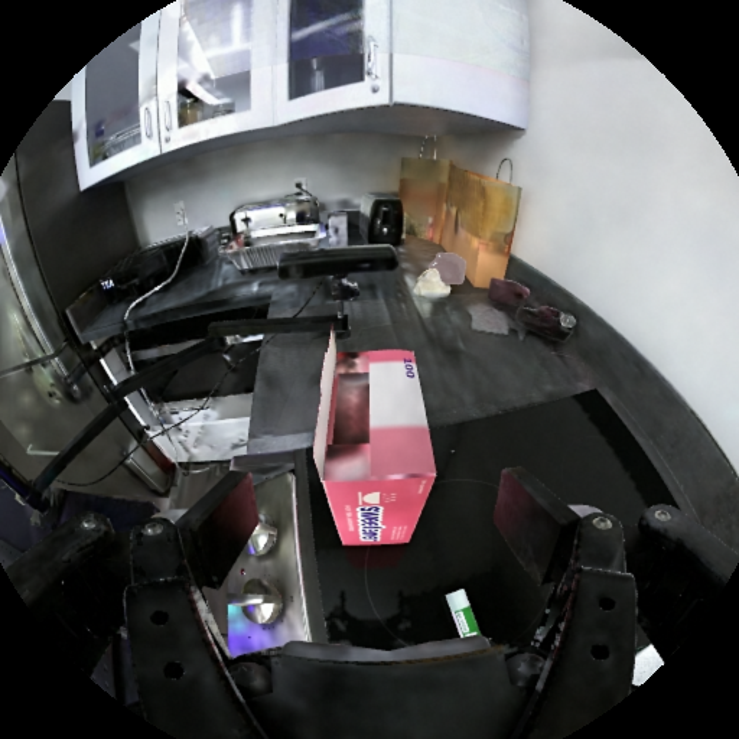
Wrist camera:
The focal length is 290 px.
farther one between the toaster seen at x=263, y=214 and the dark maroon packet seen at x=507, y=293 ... the toaster
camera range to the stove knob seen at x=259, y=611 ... 19.1 centimetres
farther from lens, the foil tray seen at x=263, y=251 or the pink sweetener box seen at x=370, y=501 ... the foil tray
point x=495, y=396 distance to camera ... 42.0 centimetres
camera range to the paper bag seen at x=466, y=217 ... 73.8 centimetres
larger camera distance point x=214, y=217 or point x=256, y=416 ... point x=214, y=217
